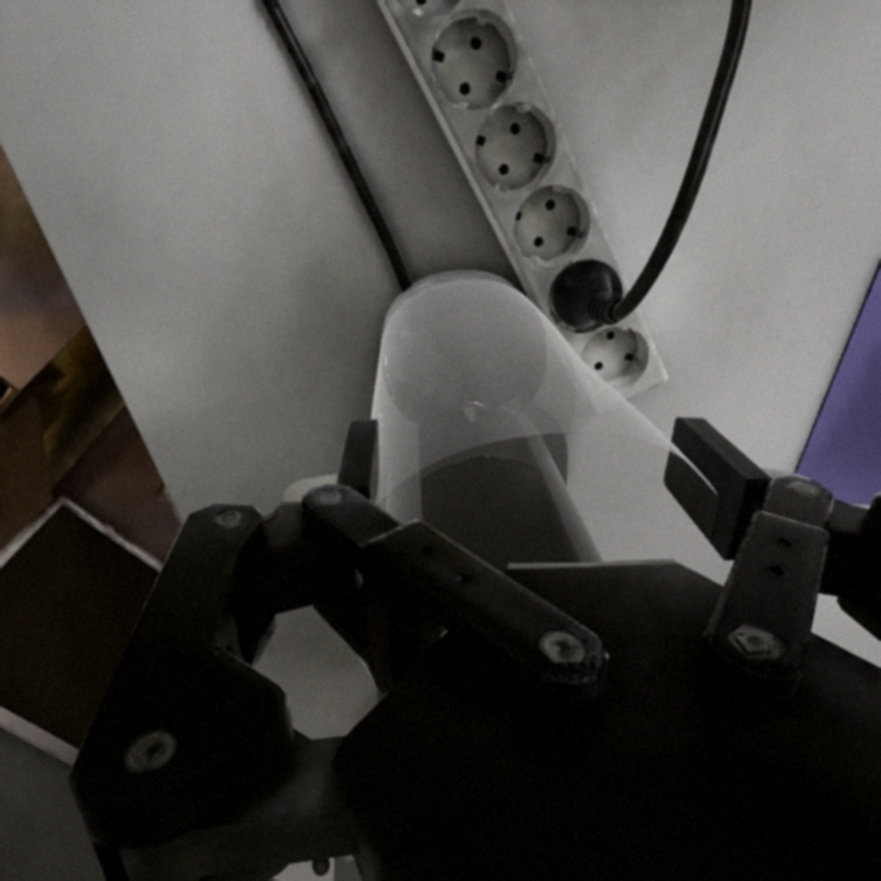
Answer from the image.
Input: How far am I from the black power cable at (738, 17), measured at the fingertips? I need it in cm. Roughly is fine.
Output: approximately 18 cm
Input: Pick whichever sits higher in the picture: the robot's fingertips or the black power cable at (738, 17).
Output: the black power cable at (738, 17)
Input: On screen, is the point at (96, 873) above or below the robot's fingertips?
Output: below
